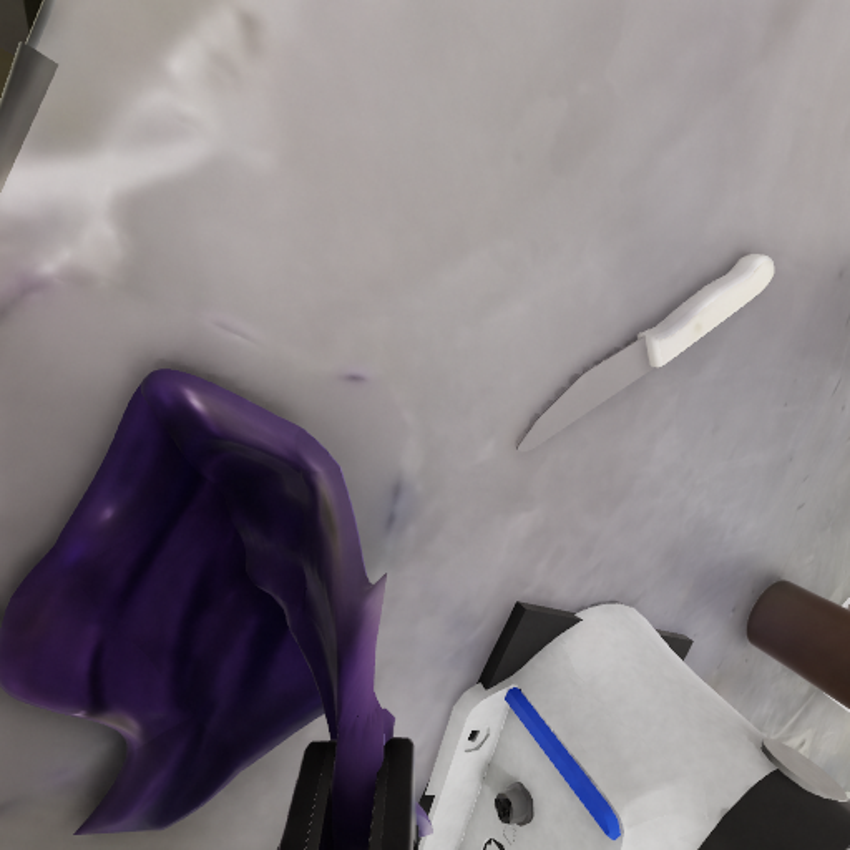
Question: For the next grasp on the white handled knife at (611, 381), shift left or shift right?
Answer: Hmm, right.

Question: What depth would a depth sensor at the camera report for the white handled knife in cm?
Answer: 27.3 centimetres.

